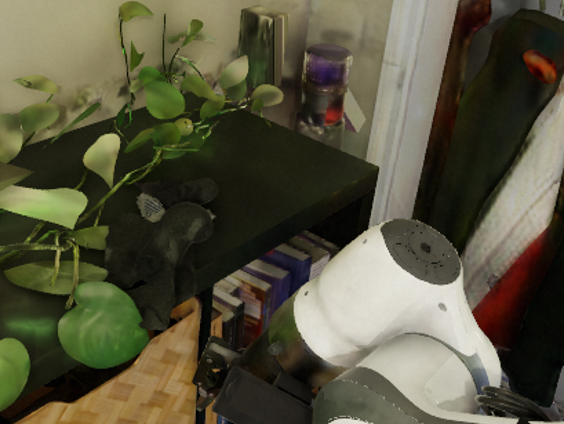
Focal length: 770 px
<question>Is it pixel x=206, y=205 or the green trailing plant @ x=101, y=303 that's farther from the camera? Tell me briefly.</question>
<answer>Probably pixel x=206, y=205.</answer>
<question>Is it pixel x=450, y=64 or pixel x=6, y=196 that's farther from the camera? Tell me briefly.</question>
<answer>Probably pixel x=450, y=64.</answer>
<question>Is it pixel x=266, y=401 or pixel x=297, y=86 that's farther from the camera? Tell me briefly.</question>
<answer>Probably pixel x=297, y=86.</answer>
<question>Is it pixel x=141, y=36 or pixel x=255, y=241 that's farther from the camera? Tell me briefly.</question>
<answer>Probably pixel x=141, y=36.</answer>
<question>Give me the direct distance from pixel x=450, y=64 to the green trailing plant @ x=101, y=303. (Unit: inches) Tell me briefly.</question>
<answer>Just about 48.8 inches.</answer>
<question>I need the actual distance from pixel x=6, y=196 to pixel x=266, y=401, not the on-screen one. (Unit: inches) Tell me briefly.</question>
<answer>Roughly 17.1 inches.</answer>
